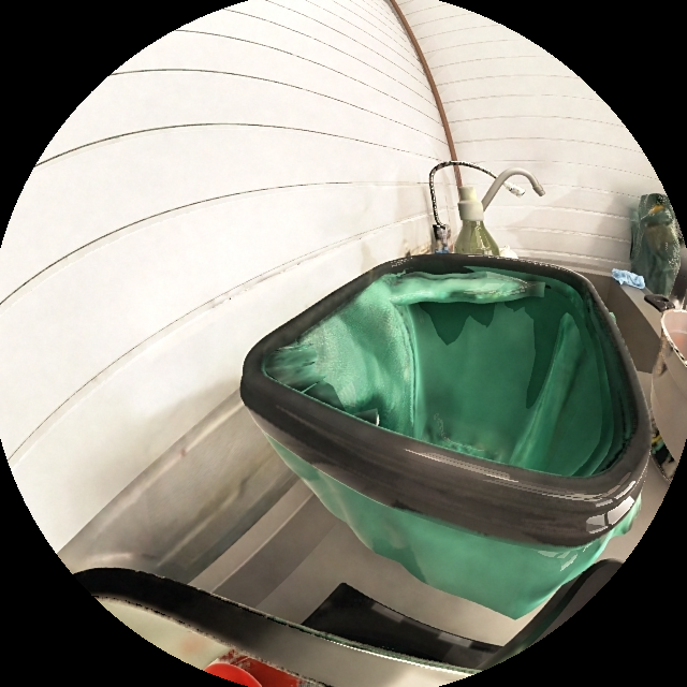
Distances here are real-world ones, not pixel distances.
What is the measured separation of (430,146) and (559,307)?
0.826m

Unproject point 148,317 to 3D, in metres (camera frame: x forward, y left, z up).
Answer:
(0.156, 0.159, 0.021)

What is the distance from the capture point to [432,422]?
0.246m

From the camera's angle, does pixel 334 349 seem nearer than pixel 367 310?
Yes

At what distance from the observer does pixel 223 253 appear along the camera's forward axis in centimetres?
20.6

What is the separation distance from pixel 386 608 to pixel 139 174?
419 millimetres

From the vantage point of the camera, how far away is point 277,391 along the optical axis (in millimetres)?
79

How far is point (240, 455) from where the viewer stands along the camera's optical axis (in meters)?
0.243

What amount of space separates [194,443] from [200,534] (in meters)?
0.126

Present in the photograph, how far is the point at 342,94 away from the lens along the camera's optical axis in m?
0.302

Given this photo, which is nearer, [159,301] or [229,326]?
[159,301]

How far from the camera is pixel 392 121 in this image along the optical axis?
0.443 metres

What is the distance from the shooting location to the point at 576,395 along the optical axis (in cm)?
8.2

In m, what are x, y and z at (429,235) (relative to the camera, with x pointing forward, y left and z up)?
(0.634, -0.250, 0.312)

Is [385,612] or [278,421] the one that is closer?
[278,421]

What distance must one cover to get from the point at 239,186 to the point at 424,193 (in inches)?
22.92

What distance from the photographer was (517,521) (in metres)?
0.034
